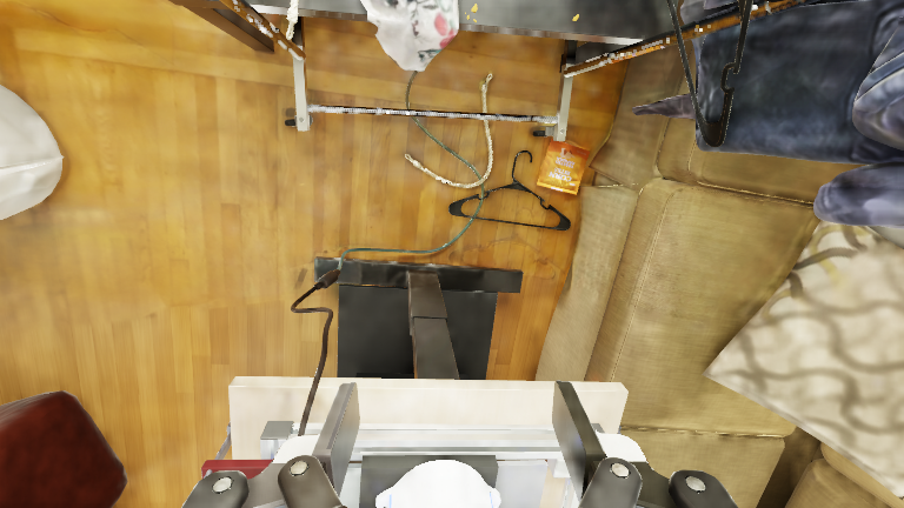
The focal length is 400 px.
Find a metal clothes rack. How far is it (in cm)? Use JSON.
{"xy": [563, 105], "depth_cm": 110.6}
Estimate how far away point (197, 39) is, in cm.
104.9
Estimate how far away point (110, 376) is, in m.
1.29
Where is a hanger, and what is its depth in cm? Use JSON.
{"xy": [565, 221], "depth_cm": 132.2}
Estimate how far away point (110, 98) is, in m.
1.06
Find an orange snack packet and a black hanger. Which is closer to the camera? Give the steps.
Orange snack packet: at (567, 165), depth ≈ 124.4 cm
Black hanger: at (711, 132), depth ≈ 61.4 cm
Compare the depths: 61.4 < 124.4
Answer: black hanger
